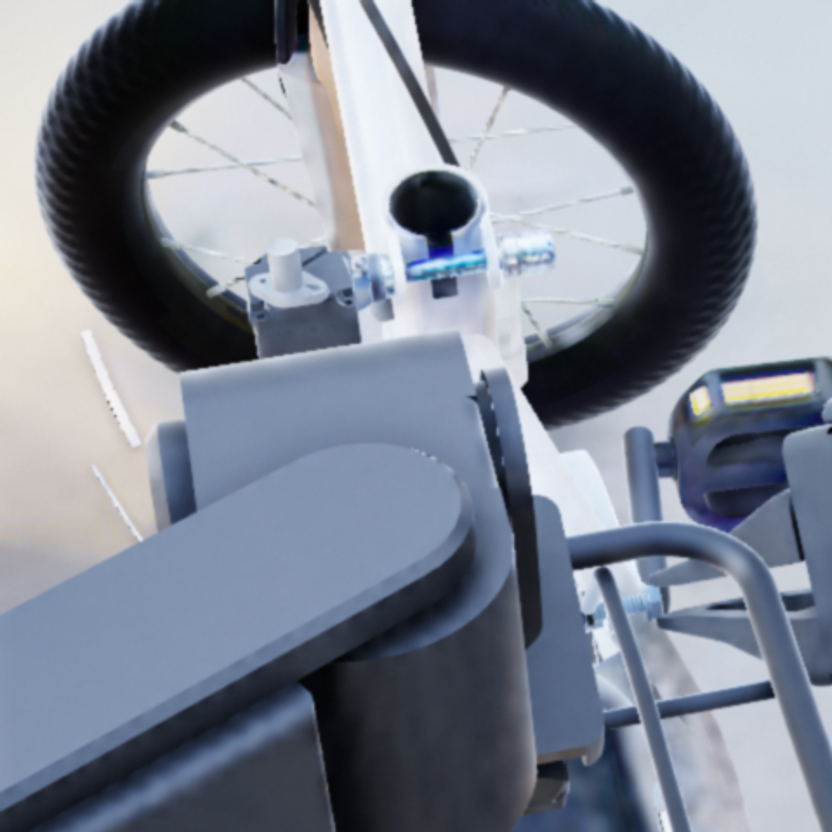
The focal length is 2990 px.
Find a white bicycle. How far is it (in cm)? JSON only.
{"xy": [422, 195], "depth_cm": 91.8}
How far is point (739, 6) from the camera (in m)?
1.870
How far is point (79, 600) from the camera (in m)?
0.530
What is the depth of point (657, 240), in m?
1.374
